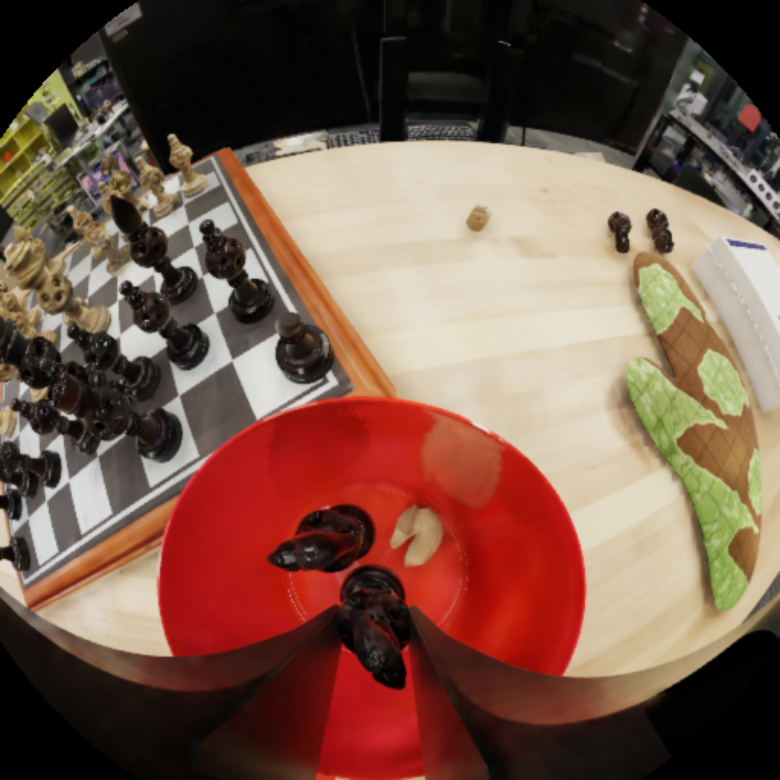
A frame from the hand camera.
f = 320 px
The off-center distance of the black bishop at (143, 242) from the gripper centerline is 13.6 centimeters left.
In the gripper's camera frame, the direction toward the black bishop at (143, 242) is up.
